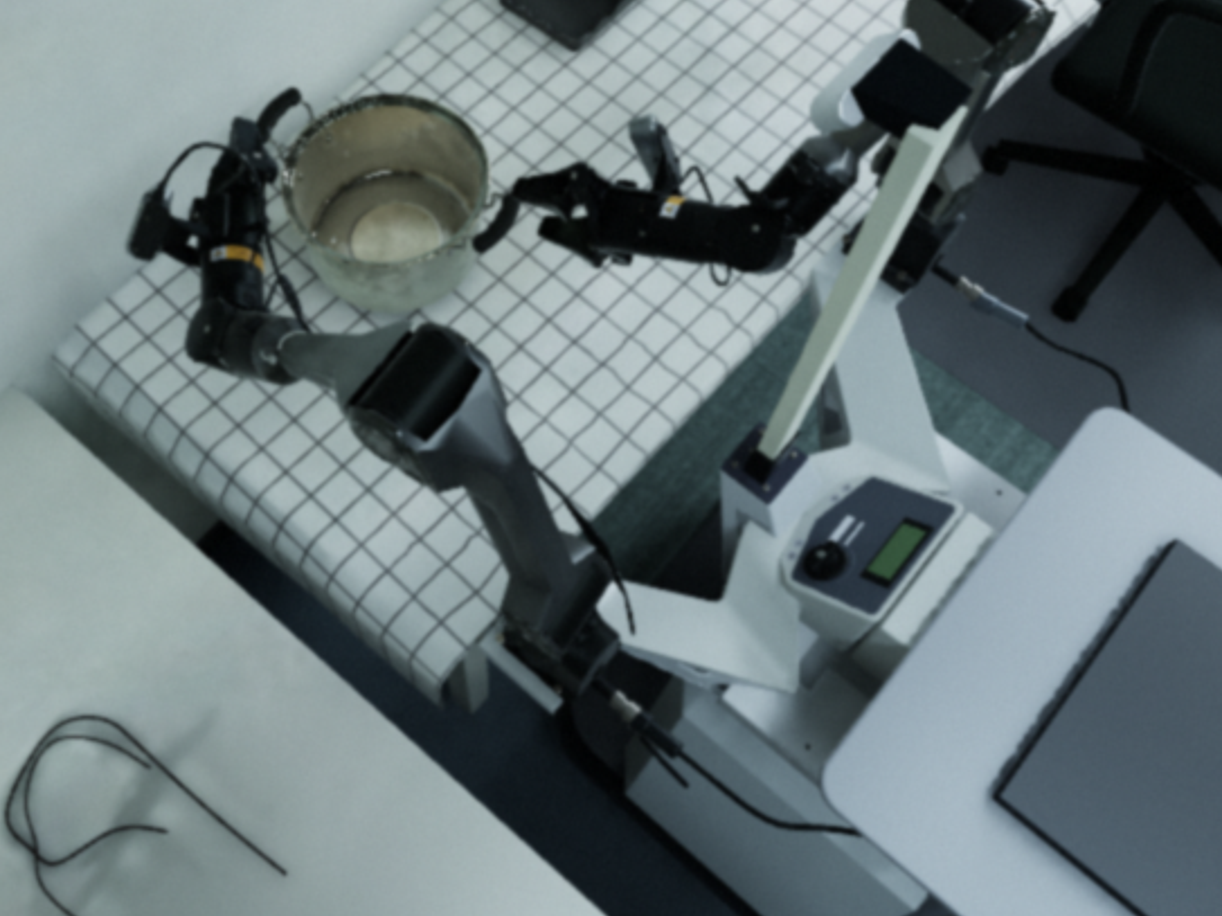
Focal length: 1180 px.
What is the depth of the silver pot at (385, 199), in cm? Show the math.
Physical size: about 24.5 cm
Edge pixels: (335, 105), (452, 292)
Size in the image = sqrt((452 - 335)^2 + (292 - 105)^2) = 221 px
Depth = focal length * physical size / size in the image = 1180 * 24.5 / 221 = 130.8 cm
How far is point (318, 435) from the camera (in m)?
1.282
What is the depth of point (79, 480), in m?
1.268
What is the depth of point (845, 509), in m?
1.247
